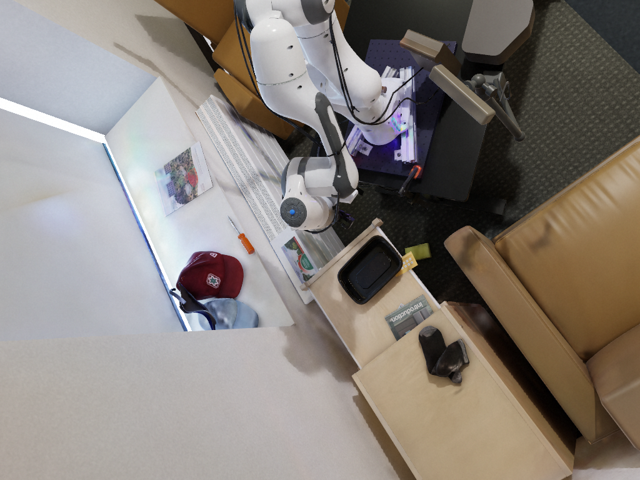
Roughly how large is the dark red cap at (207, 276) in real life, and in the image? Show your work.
Actual span ≈ 23.3 cm
Opposite edges: (181, 269), (241, 285)
Span in pixels = √((241 - 181)² + (285 - 269)²) = 62 px
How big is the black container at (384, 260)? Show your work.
Actual span ≈ 22.7 cm
Opposite edges: (346, 293), (393, 246)
Span in pixels = √((393 - 346)² + (293 - 246)²) = 66 px
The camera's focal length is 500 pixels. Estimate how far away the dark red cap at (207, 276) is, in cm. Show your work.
Distance from the camera = focal length × actual span / span in pixels = 500 × 23.3 / 62 = 187.9 cm
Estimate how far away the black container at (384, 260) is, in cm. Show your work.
Distance from the camera = focal length × actual span / span in pixels = 500 × 22.7 / 66 = 172.0 cm
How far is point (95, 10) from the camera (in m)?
2.170
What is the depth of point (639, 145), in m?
1.616
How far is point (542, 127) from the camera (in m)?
2.160
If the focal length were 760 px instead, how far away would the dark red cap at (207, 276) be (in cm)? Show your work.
Distance from the camera = focal length × actual span / span in pixels = 760 × 23.3 / 62 = 285.6 cm
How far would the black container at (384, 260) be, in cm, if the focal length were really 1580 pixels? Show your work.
Distance from the camera = focal length × actual span / span in pixels = 1580 × 22.7 / 66 = 543.4 cm
